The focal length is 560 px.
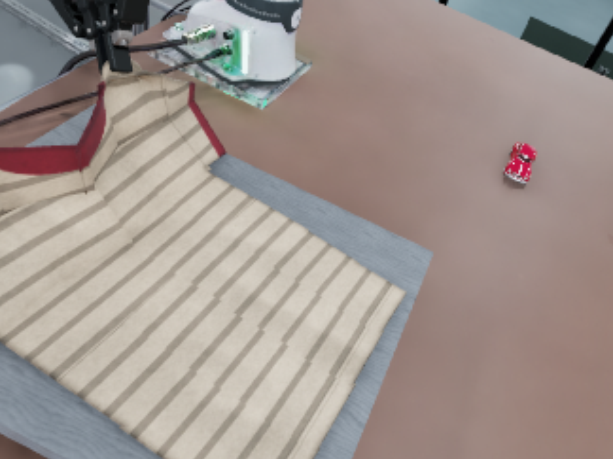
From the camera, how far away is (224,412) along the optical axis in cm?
48.0

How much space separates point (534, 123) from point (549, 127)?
36mm

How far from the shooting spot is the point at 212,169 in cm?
68.8

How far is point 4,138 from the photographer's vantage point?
784mm

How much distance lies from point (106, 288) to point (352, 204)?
1.297 ft

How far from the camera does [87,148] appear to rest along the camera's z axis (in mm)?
542

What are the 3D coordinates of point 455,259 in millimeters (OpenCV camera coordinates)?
(221, 44, 795)

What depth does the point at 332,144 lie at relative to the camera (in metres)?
0.924

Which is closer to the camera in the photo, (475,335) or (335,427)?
(335,427)

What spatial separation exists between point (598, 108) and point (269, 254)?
3.362 ft

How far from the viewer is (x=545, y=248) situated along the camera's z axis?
2.800 ft

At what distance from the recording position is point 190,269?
1.884ft

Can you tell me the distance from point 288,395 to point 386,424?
6.24 inches

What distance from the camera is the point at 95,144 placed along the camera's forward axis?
1.823 feet

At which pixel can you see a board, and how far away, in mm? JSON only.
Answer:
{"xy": [10, 388], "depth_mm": 470}

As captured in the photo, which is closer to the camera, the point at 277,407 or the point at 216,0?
the point at 277,407

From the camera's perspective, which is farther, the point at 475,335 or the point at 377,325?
the point at 475,335

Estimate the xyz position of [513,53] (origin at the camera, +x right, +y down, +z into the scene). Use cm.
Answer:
(53.2, -44.8, 134.7)
